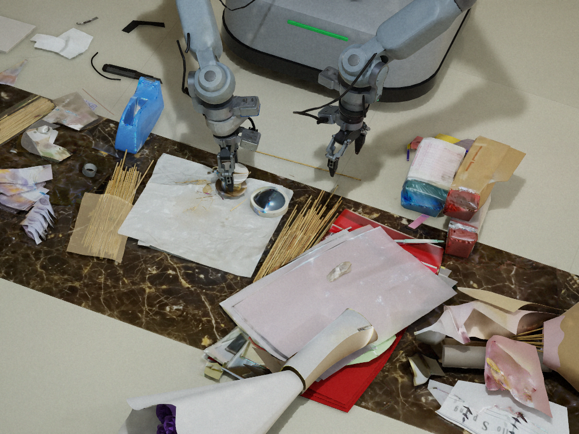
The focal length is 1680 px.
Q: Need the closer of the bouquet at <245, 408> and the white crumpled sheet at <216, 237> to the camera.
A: The bouquet
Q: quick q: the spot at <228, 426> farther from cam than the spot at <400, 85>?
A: No
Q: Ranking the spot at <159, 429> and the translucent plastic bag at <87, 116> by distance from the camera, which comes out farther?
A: The translucent plastic bag at <87, 116>
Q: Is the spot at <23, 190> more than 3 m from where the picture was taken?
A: Yes
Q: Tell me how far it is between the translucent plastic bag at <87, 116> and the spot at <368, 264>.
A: 0.83 m
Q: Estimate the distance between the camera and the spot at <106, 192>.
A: 3.99 m
